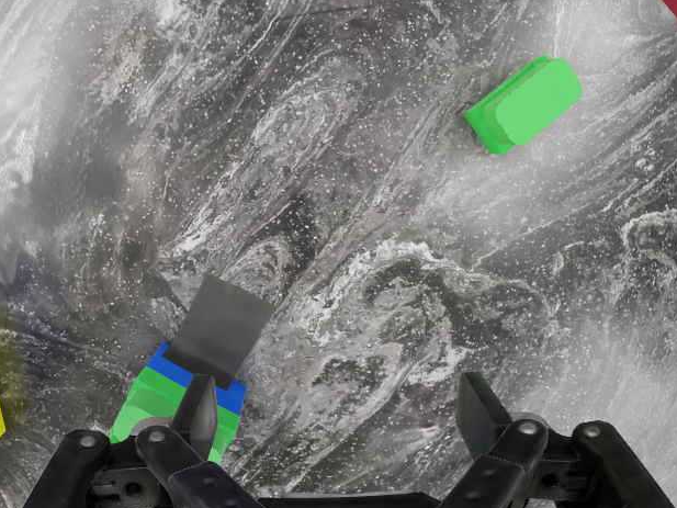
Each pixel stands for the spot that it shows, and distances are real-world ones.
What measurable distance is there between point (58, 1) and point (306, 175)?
0.206 m

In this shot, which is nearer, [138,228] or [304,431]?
[138,228]

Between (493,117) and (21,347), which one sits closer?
(493,117)

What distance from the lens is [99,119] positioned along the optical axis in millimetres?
261

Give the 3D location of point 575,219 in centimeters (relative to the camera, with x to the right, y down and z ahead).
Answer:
(16.1, -2.1, 29.3)

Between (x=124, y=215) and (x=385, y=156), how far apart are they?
0.167m

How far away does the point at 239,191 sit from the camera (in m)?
0.277

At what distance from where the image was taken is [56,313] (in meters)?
0.287

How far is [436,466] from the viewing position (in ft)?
1.076

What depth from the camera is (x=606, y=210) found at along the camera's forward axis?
0.293 m

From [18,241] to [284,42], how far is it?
0.739 ft

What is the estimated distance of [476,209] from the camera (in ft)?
0.943

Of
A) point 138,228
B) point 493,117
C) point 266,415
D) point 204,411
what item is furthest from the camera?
point 266,415

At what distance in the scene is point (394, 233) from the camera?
287 millimetres

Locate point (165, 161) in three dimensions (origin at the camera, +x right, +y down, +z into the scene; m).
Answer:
(-0.105, -0.055, 0.270)

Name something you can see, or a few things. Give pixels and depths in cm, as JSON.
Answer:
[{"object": "green block", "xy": [541, 99], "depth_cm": 23.7}]

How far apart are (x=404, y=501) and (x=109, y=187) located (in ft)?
0.838

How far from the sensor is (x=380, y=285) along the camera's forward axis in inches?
11.58
